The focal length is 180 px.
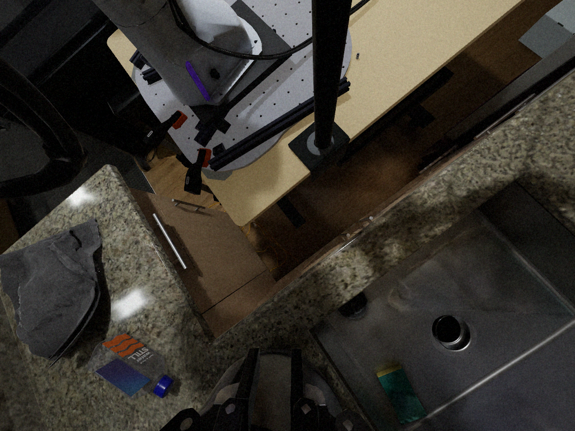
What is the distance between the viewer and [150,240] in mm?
462

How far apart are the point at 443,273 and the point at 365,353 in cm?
30.5

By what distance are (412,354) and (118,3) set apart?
2.875ft

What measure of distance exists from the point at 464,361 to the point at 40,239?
1200mm

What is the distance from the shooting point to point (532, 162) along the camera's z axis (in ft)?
1.140

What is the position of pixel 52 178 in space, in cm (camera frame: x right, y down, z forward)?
(-10.2, -1.6, 7.8)

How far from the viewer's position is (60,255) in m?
0.457

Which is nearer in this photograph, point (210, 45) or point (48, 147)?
point (48, 147)

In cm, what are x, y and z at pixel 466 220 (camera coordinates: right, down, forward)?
(48.3, 1.4, 48.5)

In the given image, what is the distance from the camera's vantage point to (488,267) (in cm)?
46.8

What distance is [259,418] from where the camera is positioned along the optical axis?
21.8 cm

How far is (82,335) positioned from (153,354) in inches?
8.89

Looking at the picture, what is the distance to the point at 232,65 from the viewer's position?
0.369 meters

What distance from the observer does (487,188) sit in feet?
1.164

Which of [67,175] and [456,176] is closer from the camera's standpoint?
[67,175]

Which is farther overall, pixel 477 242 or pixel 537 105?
pixel 477 242

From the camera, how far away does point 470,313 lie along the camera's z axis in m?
0.467
